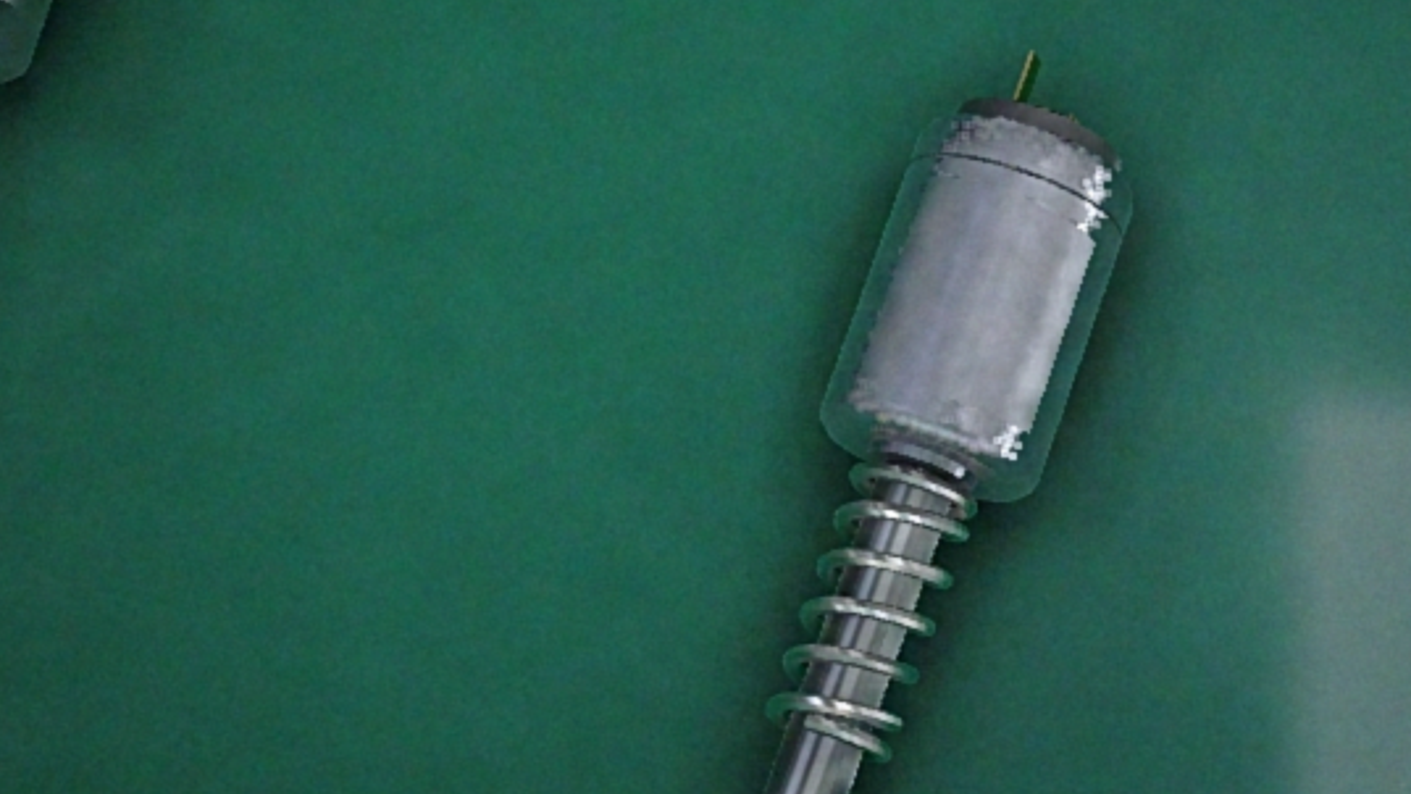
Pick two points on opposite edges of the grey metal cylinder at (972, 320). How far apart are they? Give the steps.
True size ≈ 3.5 cm
Edge pixels: (920, 470), (1046, 108)
Size in pixels = sqrt((1046 - 920)^2 + (470 - 108)^2) = 383 px
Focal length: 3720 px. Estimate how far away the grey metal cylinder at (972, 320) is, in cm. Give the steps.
Distance = focal length * true size / size in pixels = 3720 * 3.5 / 383 = 34.0 cm
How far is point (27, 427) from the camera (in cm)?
35.3
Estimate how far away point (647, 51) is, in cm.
36.1
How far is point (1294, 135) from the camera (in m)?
0.358
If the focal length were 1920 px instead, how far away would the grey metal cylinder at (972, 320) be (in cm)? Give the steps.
Distance = focal length * true size / size in pixels = 1920 * 3.5 / 383 = 17.5 cm
